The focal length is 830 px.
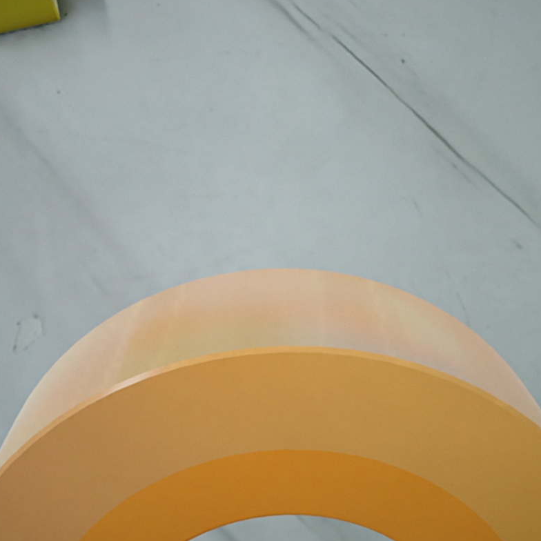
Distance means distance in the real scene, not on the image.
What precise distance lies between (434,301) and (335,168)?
0.05 metres

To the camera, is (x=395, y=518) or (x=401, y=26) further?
(x=401, y=26)

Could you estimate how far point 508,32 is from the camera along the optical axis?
0.27m

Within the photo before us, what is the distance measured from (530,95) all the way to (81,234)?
14.5 cm

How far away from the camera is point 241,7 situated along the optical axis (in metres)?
0.27

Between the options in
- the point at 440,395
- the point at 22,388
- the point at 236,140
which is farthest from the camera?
the point at 236,140

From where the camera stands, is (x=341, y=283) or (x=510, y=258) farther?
(x=510, y=258)

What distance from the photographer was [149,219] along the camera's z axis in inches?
9.78

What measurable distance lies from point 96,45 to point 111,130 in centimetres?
3.2

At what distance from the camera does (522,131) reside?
25.4 centimetres

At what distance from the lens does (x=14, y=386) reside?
0.23 meters

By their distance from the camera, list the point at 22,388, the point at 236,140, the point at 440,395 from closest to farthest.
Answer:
the point at 440,395
the point at 22,388
the point at 236,140

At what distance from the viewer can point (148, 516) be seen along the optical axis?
0.183ft

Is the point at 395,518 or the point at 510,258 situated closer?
the point at 395,518

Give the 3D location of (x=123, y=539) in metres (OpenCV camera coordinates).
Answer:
(-0.010, 0.018, 0.056)

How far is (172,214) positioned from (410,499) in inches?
7.85

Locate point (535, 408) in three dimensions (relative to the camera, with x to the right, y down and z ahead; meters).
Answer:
(0.019, 0.010, 0.061)

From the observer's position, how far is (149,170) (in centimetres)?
25.4

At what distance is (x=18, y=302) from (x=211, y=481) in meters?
0.20

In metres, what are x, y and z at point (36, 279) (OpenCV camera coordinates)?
(-0.069, 0.003, 0.243)

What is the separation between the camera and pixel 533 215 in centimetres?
24.5

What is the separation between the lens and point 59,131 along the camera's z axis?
0.851 feet
